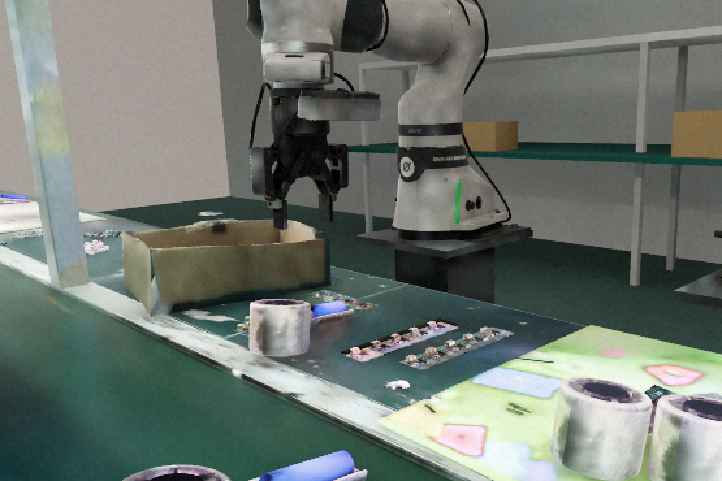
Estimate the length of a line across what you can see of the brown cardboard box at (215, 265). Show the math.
Actual size: about 29.5 cm
Edge pixels: (123, 275), (330, 254)
Apparent size = sqrt((330 - 123)^2 + (275 - 254)^2) = 208 px
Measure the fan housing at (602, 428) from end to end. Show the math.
Actual size: about 5.8 cm
Edge pixels: (554, 421), (646, 436)
Apparent size = sqrt((646 - 554)^2 + (436 - 421)^2) = 93 px
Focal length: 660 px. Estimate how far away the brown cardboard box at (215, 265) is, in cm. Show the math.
Depth = focal length * actual size / apparent size = 660 * 29.5 / 208 = 93.6 cm
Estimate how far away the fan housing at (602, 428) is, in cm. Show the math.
Depth = focal length * actual size / apparent size = 660 * 5.8 / 93 = 41.2 cm
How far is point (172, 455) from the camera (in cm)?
49.4
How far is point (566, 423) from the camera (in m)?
0.428
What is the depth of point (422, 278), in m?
1.200
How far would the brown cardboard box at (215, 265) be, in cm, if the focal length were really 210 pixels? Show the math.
Depth = focal length * actual size / apparent size = 210 * 29.5 / 208 = 29.8 cm
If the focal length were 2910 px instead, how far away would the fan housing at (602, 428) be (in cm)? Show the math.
Depth = focal length * actual size / apparent size = 2910 * 5.8 / 93 = 181.5 cm
